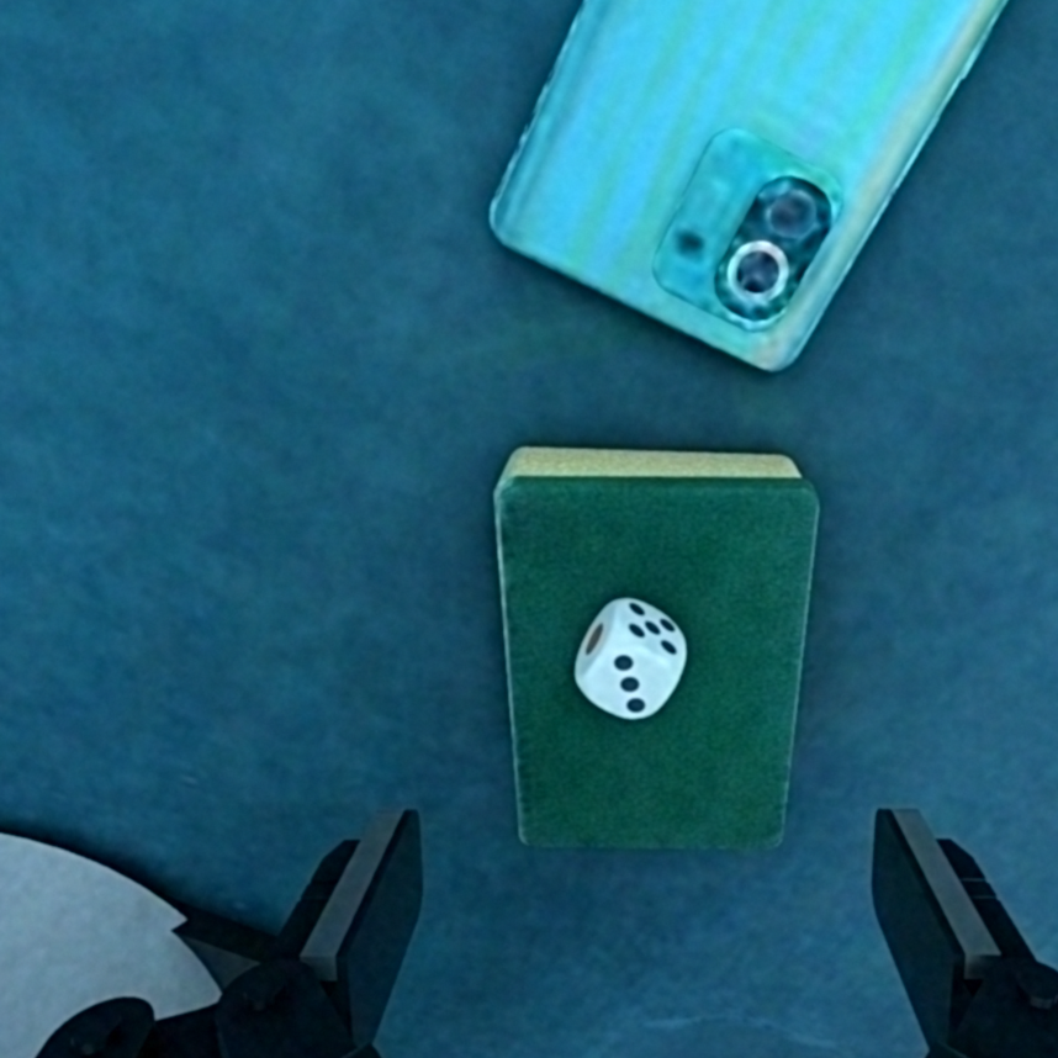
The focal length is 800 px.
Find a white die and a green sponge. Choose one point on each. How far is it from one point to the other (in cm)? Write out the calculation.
White die: pixel (635, 657), depth ~ 15.9 cm
Green sponge: pixel (730, 534), depth ~ 16.7 cm
Difference across the image ~ 3.1 cm
Depth difference = 16.7 - 15.9 = 0.8 cm
Distance = sqrt(difference across the image**2 + depth difference**2) = sqrt(3.1**2 + 0.8**2) = 3.2 cm
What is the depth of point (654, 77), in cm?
15.0
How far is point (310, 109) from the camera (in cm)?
16.0
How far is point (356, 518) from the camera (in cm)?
19.7
